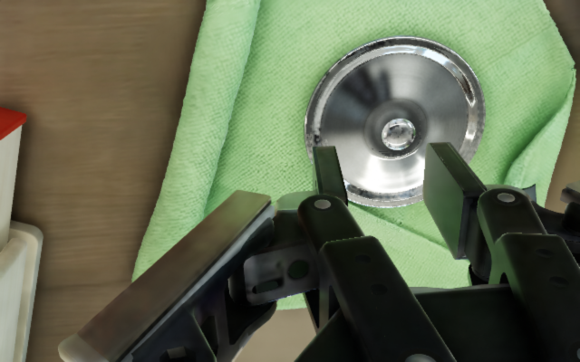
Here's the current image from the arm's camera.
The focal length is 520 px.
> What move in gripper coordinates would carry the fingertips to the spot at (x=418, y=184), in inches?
Right: 1.8 inches / down: 2.4 inches / forward: 4.2 inches
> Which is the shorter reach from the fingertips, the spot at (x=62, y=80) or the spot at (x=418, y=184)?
The spot at (x=418, y=184)
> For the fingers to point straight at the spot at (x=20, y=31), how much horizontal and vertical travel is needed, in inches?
Left: 6.3 inches / up: 1.0 inches
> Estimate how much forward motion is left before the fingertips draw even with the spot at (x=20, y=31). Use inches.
Roughly 4.3 inches
